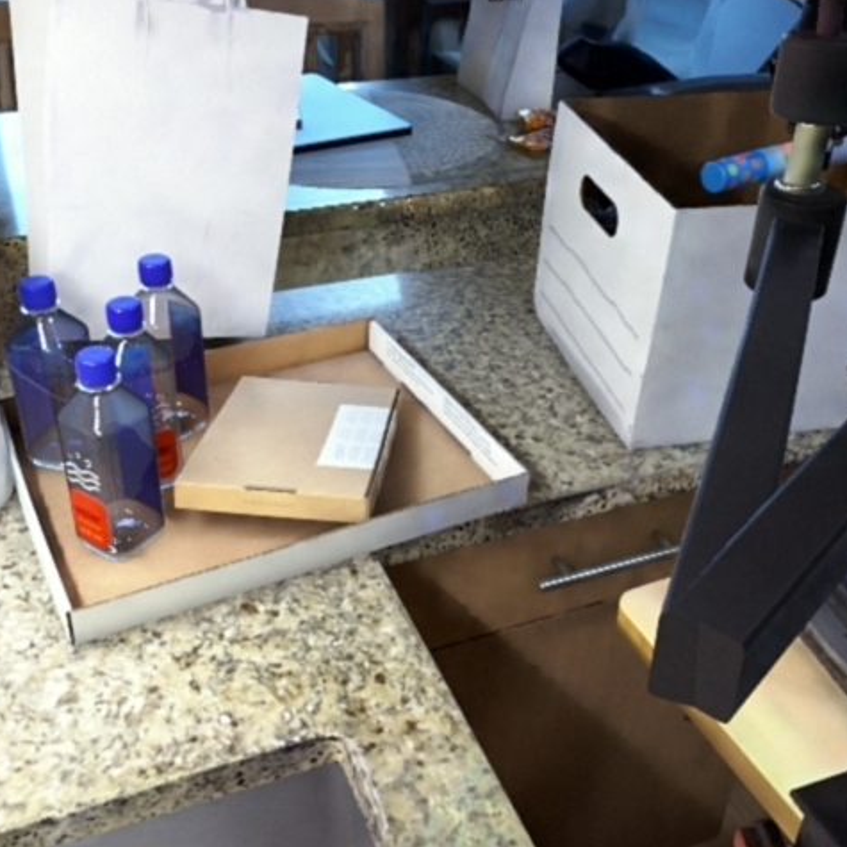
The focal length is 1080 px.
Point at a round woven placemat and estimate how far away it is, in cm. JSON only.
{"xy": [416, 159], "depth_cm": 139.7}
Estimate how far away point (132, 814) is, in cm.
71.3
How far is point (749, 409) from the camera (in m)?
0.280
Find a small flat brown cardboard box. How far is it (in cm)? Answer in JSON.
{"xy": [348, 435], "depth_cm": 98.4}
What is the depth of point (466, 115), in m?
1.572
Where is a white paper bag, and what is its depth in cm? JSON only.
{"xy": [205, 145], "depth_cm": 104.0}
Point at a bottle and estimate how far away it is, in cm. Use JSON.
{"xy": [104, 491], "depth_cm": 84.7}
